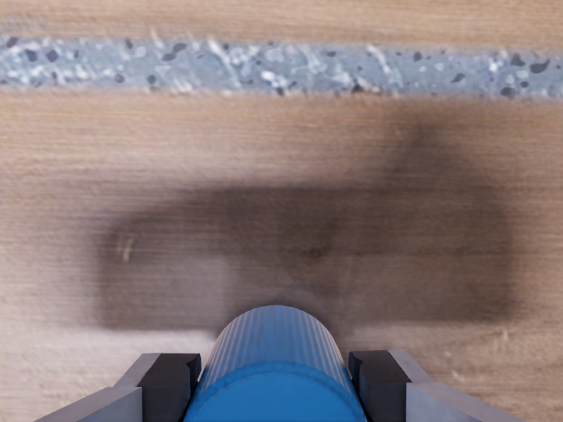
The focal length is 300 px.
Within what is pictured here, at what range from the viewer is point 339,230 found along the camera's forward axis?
0.109 metres

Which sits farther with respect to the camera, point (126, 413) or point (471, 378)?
point (471, 378)

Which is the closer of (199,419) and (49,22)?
(199,419)

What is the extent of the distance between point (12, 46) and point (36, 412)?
5.10 inches

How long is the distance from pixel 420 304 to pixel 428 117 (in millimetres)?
68

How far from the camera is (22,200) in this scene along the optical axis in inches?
4.19

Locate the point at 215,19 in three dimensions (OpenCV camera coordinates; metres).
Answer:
(-0.023, -0.068, 0.107)

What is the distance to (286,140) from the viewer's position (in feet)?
0.355

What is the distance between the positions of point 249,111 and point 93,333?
9.7cm

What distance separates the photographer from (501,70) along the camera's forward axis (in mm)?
110

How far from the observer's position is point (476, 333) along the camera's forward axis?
11.1cm

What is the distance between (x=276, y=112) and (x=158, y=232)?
0.060 metres

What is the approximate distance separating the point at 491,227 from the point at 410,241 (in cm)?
3.0

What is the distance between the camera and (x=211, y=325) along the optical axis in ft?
0.356

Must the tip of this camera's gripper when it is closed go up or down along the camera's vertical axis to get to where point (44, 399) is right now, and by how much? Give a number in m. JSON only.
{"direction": "down", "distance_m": 0.022}

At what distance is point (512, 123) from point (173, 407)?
13.8 cm

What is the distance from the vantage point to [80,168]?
0.350ft

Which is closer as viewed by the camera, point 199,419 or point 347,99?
point 199,419

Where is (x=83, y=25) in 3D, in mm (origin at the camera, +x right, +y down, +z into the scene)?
(-70, -65, 106)

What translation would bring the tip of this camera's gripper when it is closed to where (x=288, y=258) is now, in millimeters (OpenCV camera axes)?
(4, -28, 25)

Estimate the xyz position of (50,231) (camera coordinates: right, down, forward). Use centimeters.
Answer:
(-8.2, 0.7, 10.7)

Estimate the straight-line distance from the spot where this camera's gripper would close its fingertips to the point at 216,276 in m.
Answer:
0.039

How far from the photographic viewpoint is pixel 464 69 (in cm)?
10.9

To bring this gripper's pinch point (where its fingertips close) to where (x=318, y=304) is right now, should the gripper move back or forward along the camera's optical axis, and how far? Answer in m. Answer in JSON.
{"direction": "forward", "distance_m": 0.026}

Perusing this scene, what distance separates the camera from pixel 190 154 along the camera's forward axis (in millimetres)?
108
